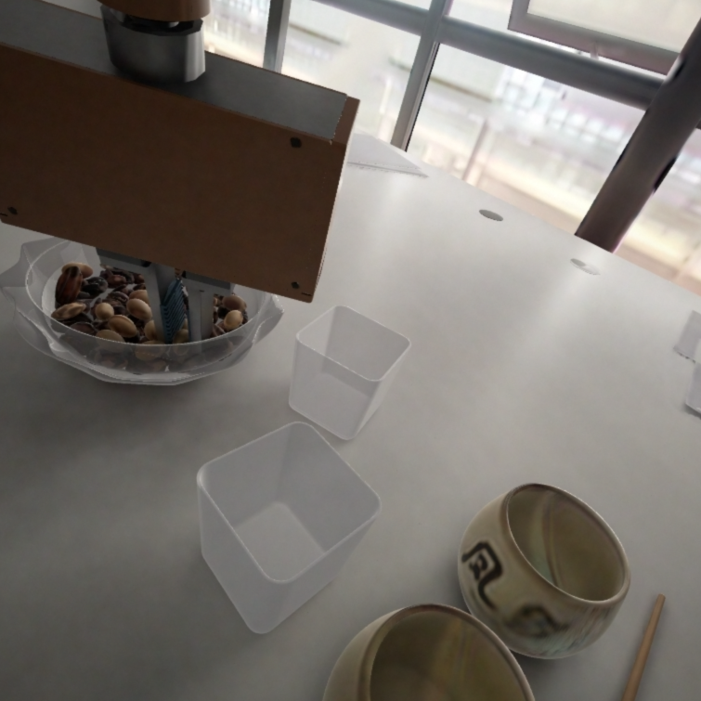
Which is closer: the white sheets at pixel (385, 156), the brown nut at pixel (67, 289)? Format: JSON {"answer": "brown nut"}
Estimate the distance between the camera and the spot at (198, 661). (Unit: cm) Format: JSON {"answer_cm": 19.6}
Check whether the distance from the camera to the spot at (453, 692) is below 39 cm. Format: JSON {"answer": true}
